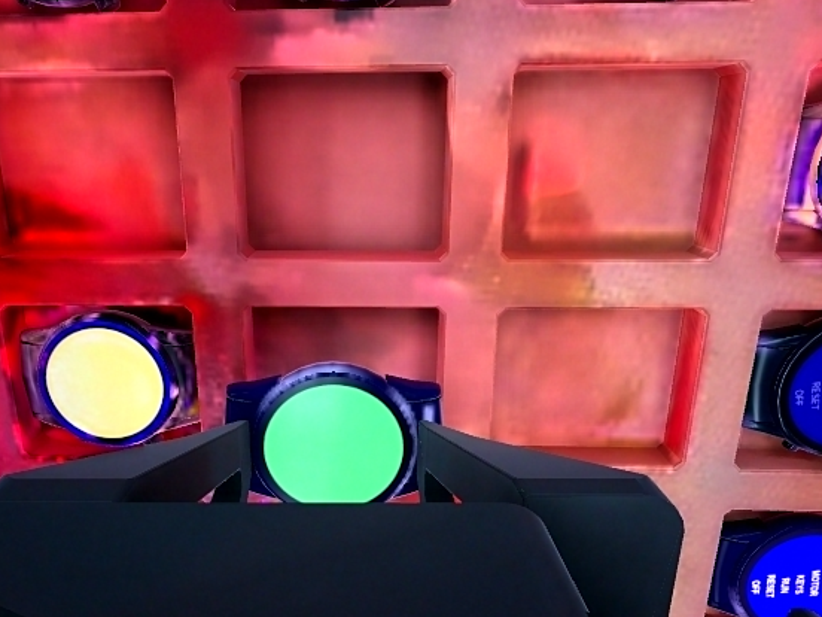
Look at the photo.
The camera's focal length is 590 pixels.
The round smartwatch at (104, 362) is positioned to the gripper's left.
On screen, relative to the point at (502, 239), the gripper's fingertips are lower.
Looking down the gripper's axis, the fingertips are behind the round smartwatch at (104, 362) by 2.4 centimeters.
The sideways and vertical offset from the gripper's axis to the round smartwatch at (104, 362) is 6.6 centimeters left and 1.3 centimeters up.
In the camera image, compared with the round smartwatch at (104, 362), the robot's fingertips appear lower.
